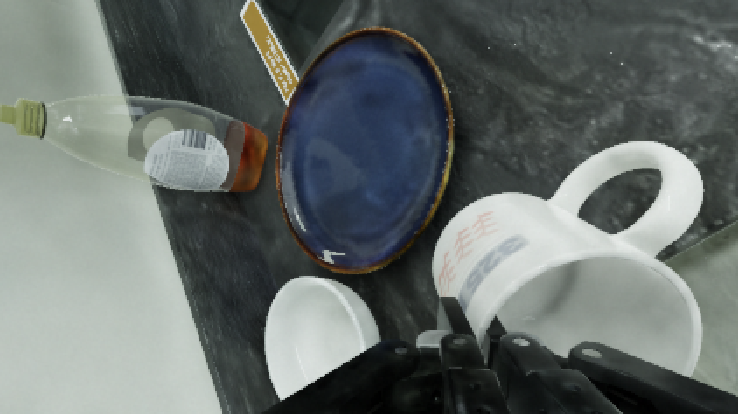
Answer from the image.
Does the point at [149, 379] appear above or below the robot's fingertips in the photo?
below
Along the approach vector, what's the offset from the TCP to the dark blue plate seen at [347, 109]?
approx. 258 mm
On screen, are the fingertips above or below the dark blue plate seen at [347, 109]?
below
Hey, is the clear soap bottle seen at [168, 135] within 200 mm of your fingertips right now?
no
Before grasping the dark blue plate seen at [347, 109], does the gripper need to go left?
yes
